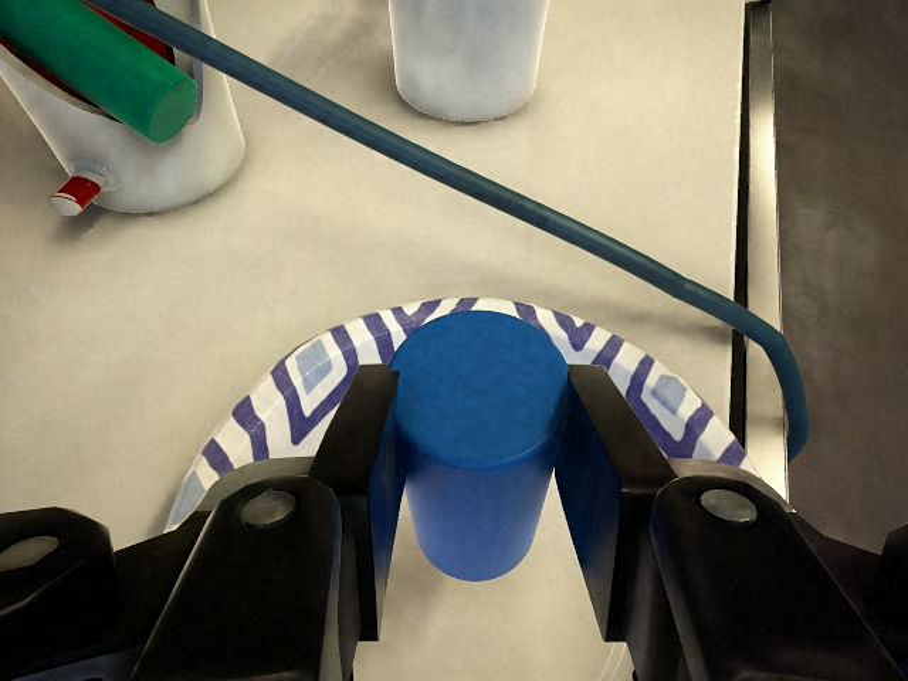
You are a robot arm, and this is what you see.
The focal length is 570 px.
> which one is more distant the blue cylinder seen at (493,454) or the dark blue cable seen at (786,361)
the dark blue cable
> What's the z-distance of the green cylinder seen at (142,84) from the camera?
20.1 centimeters
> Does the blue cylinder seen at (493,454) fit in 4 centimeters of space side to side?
yes
